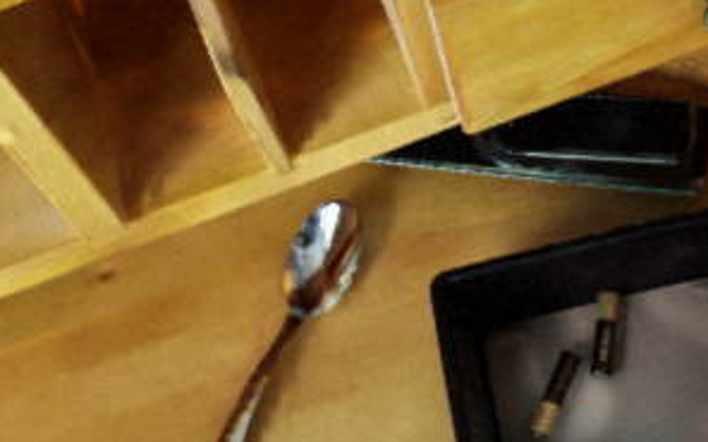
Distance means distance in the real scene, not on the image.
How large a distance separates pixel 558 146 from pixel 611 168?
2.9 cm

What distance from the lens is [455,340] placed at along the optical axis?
553 millimetres

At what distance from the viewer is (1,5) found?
0.285 metres

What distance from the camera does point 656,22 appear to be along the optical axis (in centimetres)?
44.5

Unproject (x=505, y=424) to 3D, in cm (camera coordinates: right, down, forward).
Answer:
(7.3, 9.7, 57.0)

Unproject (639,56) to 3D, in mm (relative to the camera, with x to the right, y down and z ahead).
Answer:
(110, -64, 460)

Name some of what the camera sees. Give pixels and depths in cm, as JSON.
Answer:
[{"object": "black open box", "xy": [682, 323], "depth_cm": 57.4}, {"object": "metal spoon", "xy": [328, 232], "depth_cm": 63.3}]

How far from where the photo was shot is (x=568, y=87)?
464mm

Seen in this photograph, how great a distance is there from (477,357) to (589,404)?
59 mm

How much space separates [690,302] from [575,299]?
0.055m

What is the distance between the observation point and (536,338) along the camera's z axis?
0.587 m

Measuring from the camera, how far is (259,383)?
0.597 m

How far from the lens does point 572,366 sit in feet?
1.860

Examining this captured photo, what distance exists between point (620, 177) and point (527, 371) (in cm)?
11.2

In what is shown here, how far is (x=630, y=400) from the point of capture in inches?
22.12
